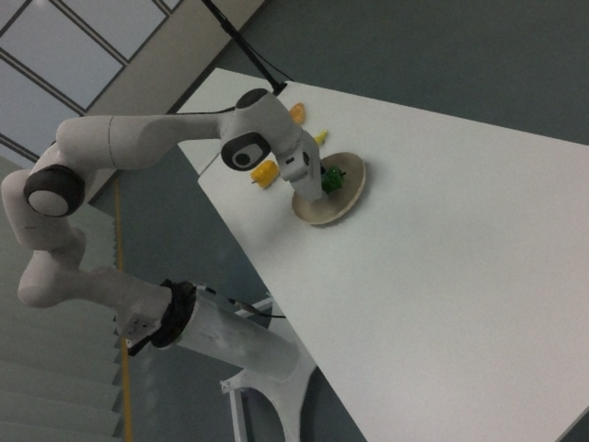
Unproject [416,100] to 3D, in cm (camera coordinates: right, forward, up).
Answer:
(76.9, 211.7, 75.8)

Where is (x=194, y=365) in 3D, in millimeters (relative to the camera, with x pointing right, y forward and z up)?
(-619, 2080, -893)

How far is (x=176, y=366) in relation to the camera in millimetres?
2179

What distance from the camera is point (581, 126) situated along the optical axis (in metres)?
1.40

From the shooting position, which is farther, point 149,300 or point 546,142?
point 149,300

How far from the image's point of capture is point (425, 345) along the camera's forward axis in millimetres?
550

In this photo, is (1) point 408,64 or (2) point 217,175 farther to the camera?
(1) point 408,64

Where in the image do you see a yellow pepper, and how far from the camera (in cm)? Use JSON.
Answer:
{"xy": [264, 171], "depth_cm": 107.8}

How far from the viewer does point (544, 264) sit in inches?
19.99

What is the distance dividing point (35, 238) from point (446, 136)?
3.207 feet

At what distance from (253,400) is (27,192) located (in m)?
1.43

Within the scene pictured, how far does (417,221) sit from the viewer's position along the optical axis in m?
0.69

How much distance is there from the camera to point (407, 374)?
54.4 cm

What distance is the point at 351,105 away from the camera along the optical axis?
1.06m

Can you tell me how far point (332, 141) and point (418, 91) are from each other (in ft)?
4.74

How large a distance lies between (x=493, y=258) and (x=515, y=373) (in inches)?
7.02

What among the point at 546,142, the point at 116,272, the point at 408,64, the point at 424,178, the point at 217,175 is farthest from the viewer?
the point at 408,64

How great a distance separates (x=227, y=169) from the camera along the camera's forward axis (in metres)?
1.37
